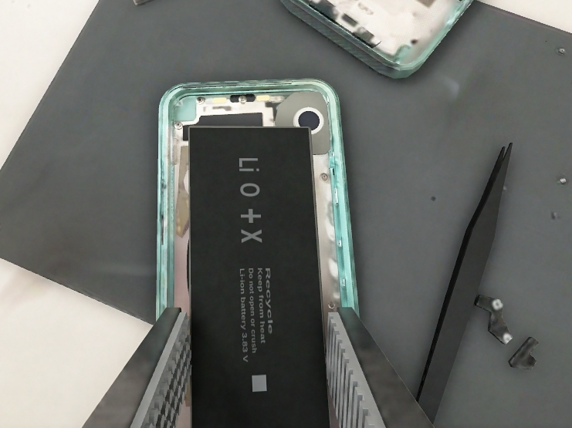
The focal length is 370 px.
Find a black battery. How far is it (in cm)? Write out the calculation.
Location: (279, 270)
Opposite edges: (189, 277), (321, 276)
Apparent size = sqrt((321 - 189)**2 + (277 - 276)**2) = 132 px
True size ~ 4.3 cm
Depth = focal length * true size / apparent size = 370 * 4.3 / 132 = 12.1 cm
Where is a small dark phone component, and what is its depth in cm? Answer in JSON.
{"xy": [517, 359], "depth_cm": 13.8}
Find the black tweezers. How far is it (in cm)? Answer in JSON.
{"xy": [437, 381], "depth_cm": 13.5}
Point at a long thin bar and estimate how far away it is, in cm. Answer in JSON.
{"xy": [138, 1], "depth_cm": 16.9}
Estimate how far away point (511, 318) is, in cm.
14.3
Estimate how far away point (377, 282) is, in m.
0.146
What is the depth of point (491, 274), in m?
0.146
